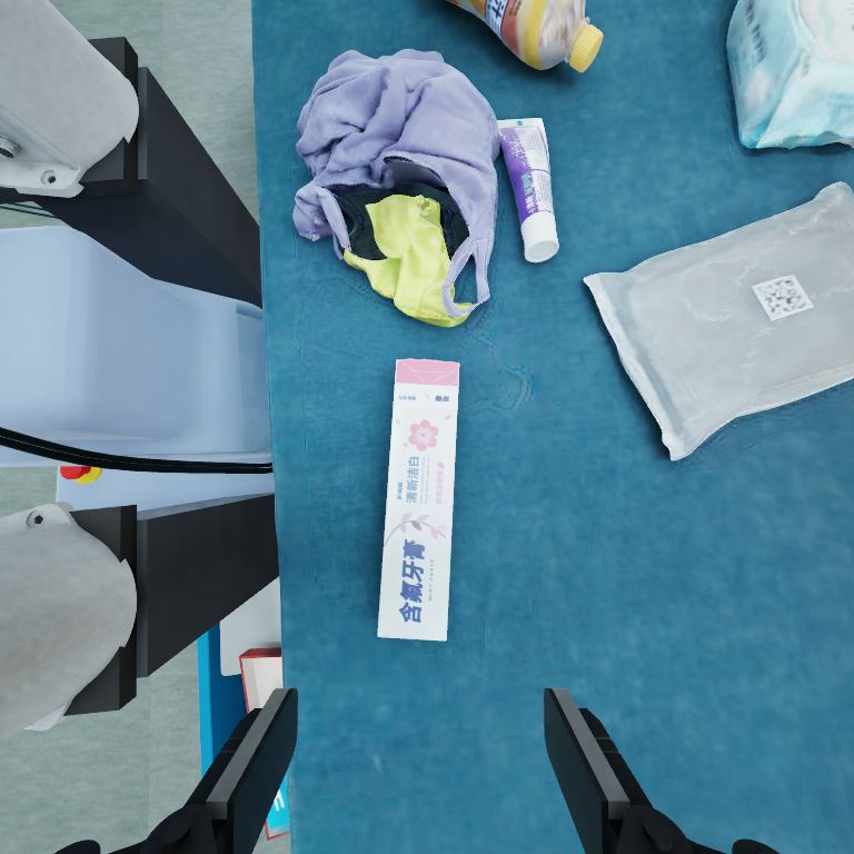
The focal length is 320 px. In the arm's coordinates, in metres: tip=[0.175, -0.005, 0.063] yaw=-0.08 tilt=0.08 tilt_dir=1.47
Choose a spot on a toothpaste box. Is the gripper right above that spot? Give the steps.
Toothpaste box: pixel (418, 498)
Going straight down, the gripper lands at: (424, 569)
Gap right in the picture ≈ -0.005 m
Gap up in the picture ≈ 0.057 m
Picture right, in the arm's axes = (cos(yaw), sin(yaw)) = (cos(-0.08), sin(-0.08)) = (0.997, -0.080)
Picture up, in the arm's axes = (-sin(yaw), cos(yaw)) = (0.080, 0.997)
Move = gap right × picture right + gap up × picture up = -0.005 × (0.997, -0.080) + 0.057 × (0.080, 0.997) = (0.000, 0.057) m
New position = tip + move = (0.175, -0.005) + (0.000, 0.057) = (0.175, 0.052) m
Length of the move = √(0.000² + 0.057²) = 0.057 m
Lined up (within 0.02 m)? 0.057 ≥ 0.02, so no
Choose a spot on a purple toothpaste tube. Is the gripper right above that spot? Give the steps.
Purple toothpaste tube: pixel (537, 191)
Going straight down, the gripper lands at: (424, 569)
Gap right in the picture ≈ 0.108 m
Gap up in the picture ≈ 0.347 m
Picture right, in the arm's axes = (cos(yaw), sin(yaw)) = (cos(-0.08), sin(-0.08)) = (0.997, -0.080)
Picture up, in the arm's axes = (-sin(yaw), cos(yaw)) = (0.080, 0.997)
Move = gap right × picture right + gap up × picture up = 0.108 × (0.997, -0.080) + 0.347 × (0.080, 0.997) = (0.135, 0.337) m
New position = tip + move = (0.175, -0.005) + (0.135, 0.337) = (0.310, 0.332) m
Length of the move = √(0.135² + 0.337²) = 0.363 m
Lined up (within 0.02 m)? 0.363 ≥ 0.02, so no
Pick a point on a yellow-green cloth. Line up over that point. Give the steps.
Yellow-green cloth: pixel (424, 242)
Going straight down, the gripper lands at: (424, 569)
Gap right in the picture ≈ -0.002 m
Gap up in the picture ≈ 0.296 m
Picture right, in the arm's axes = (cos(yaw), sin(yaw)) = (cos(-0.08), sin(-0.08)) = (0.997, -0.080)
Picture up, in the arm's axes = (-sin(yaw), cos(yaw)) = (0.080, 0.997)
Move = gap right × picture right + gap up × picture up = -0.002 × (0.997, -0.080) + 0.296 × (0.080, 0.997) = (0.022, 0.295) m
New position = tip + move = (0.175, -0.005) + (0.022, 0.295) = (0.197, 0.290) m
Length of the move = √(0.022² + 0.295²) = 0.296 m
Lined up before the move (within 0.02 m)? 0.296 ≥ 0.02, so no
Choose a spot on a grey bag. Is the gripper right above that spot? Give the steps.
Grey bag: pixel (697, 371)
Going straight down, the gripper lands at: (424, 569)
Gap right in the picture ≈ 0.246 m
Gap up in the picture ≈ 0.169 m
Picture right, in the arm's axes = (cos(yaw), sin(yaw)) = (cos(-0.08), sin(-0.08)) = (0.997, -0.080)
Picture up, in the arm's axes = (-sin(yaw), cos(yaw)) = (0.080, 0.997)
Move = gap right × picture right + gap up × picture up = 0.246 × (0.997, -0.080) + 0.169 × (0.080, 0.997) = (0.259, 0.149) m
New position = tip + move = (0.175, -0.005) + (0.259, 0.149) = (0.434, 0.144) m
Length of the move = √(0.259² + 0.149²) = 0.299 m
Lined up (within 0.02 m)? 0.299 ≥ 0.02, so no
